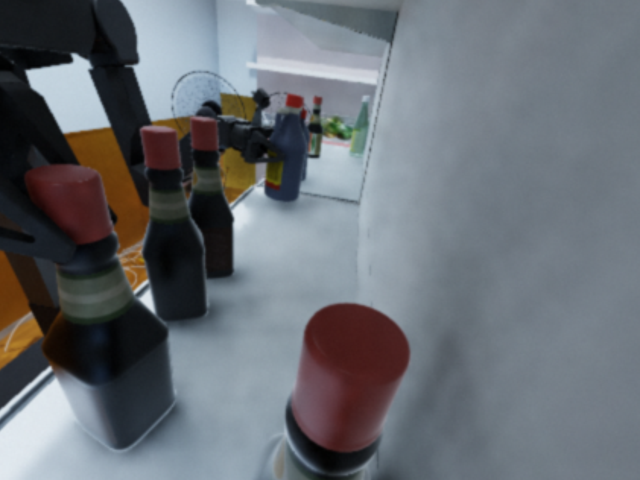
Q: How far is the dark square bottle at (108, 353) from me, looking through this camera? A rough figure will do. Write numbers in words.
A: Seventeen centimetres.
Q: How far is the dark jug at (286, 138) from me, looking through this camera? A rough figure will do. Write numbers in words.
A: Sixty-five centimetres.
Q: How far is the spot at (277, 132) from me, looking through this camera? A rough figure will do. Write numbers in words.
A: Sixty-five centimetres.
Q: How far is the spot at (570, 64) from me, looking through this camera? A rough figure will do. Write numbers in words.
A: Seven centimetres.
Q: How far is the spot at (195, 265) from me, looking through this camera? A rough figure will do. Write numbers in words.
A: Thirty-two centimetres.
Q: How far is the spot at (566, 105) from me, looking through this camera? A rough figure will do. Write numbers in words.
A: Seven centimetres.
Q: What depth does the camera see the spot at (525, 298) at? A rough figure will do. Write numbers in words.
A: Seven centimetres.
